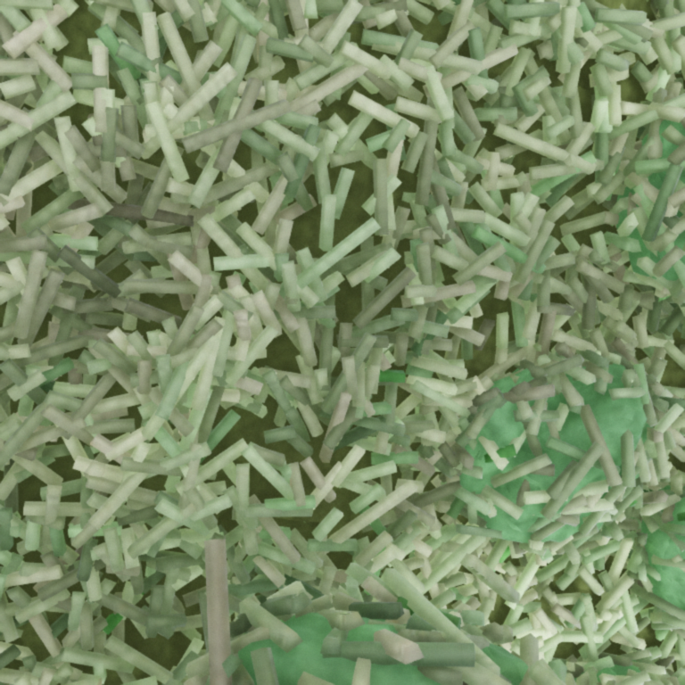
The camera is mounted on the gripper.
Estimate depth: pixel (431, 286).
~104 mm

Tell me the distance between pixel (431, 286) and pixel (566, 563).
~58 mm

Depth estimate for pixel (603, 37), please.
~101 mm

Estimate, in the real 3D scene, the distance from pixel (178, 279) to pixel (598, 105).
~60 mm

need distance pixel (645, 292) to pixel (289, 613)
~77 mm

